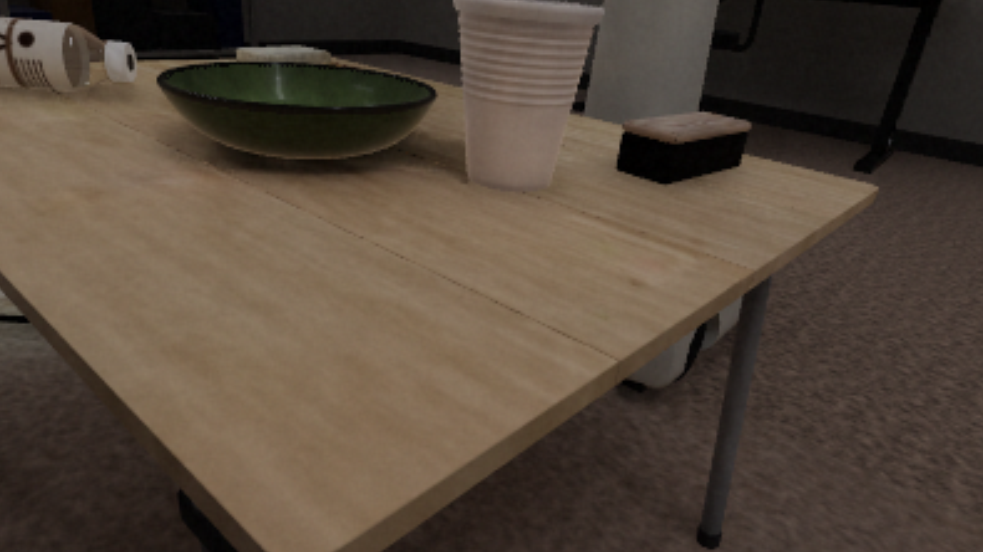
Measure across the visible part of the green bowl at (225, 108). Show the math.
Real span: about 17.1 cm
Edge pixels: (176, 110), (428, 110)
Span in the image = 428 - 176 = 252 px
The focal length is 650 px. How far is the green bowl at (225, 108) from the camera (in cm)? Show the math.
Distance = focal length * real span / span in the image = 650 * 17.1 / 252 = 44.1 cm
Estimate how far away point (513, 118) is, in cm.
43.2
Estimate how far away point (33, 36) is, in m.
0.590
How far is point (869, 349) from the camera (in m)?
1.276
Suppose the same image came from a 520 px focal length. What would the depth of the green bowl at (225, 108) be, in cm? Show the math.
Distance = focal length * real span / span in the image = 520 * 17.1 / 252 = 35.3 cm
